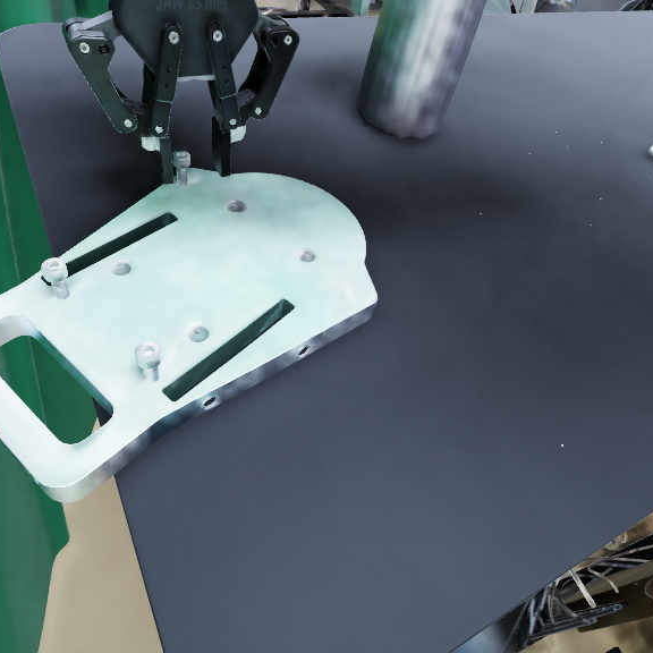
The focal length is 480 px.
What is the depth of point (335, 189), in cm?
43.0
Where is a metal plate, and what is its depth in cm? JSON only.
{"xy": [172, 273], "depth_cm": 31.0}
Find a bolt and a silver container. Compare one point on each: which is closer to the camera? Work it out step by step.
Bolt: at (151, 361), depth ≈ 23.9 cm
Silver container: at (413, 70), depth ≈ 44.9 cm
Depths: 23.9 < 44.9
Closer: bolt
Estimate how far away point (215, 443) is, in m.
0.27
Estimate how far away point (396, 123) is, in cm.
48.8
